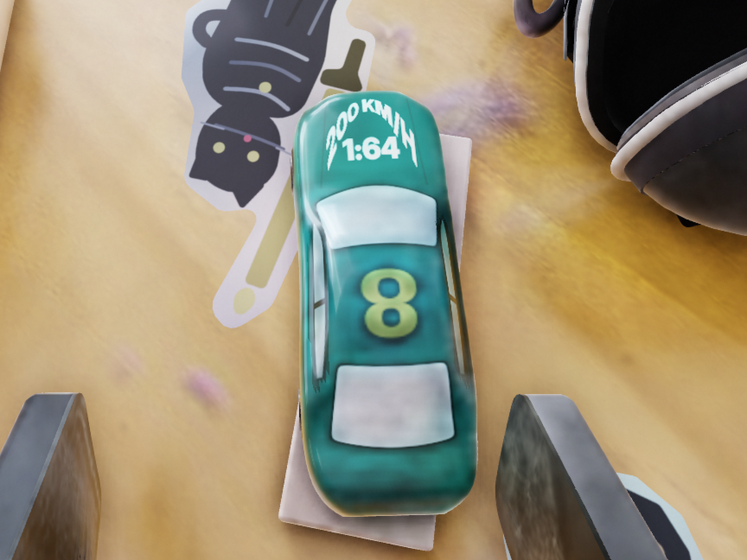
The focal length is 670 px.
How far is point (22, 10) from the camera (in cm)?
16.3
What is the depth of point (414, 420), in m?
0.097
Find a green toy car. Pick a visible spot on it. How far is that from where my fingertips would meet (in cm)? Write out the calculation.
Where the fingertips would meet: pixel (302, 428), depth ≈ 9.7 cm
Green toy car: pixel (423, 451), depth ≈ 9.6 cm
Ahead = object depth - fingertip depth = 9.6 - 9.7 = -0.1 cm
Right of the fingertips ≈ 1.7 cm
Down from the fingertips ≈ 0.3 cm
Distance = √(ahead² + right² + down²) = √((-0.1)² + 1.7² + 0.3²) = 1.7 cm
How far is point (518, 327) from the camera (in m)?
0.132
